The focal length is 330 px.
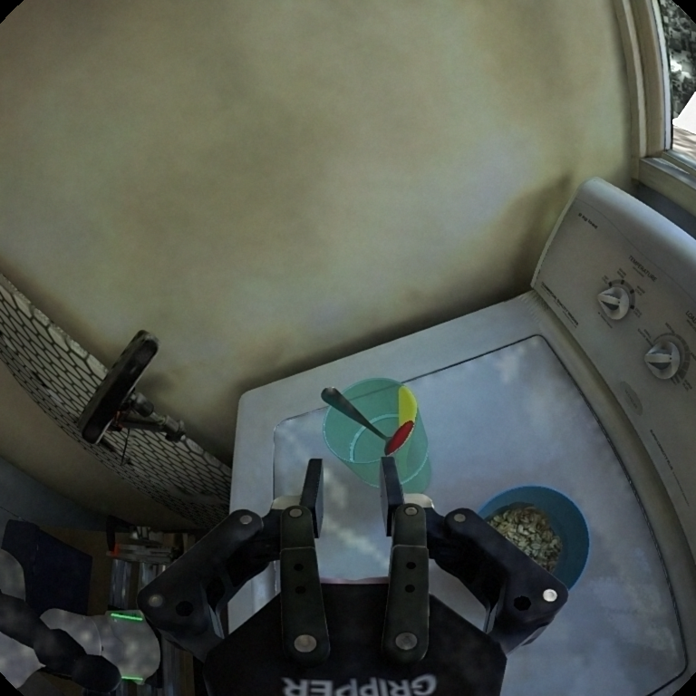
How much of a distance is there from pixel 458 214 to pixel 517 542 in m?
0.431

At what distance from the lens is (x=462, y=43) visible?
0.865 feet

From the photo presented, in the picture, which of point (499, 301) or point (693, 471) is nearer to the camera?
point (693, 471)

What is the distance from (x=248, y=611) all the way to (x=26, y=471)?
159.2cm

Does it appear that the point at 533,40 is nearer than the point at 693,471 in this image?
No

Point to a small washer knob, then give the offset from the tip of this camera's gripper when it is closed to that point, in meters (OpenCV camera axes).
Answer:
(658,365), offset (0.314, -0.046, 0.068)

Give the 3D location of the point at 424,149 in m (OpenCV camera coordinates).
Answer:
(0.101, -0.263, 0.370)

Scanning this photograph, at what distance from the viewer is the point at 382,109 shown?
1.082ft

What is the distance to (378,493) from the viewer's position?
1.187ft

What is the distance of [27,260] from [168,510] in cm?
124.1

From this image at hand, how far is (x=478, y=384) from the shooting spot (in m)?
0.413

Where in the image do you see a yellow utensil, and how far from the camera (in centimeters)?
(409, 409), 24.3 centimeters

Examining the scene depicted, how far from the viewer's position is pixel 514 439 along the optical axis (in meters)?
0.342

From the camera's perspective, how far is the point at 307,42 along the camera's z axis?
26.0 centimetres

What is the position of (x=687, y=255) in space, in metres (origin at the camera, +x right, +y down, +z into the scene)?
(0.358, -0.098, 0.202)

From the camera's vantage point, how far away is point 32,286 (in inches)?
16.04

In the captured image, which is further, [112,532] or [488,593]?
[112,532]

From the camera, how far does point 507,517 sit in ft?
0.860

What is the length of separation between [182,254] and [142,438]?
446mm
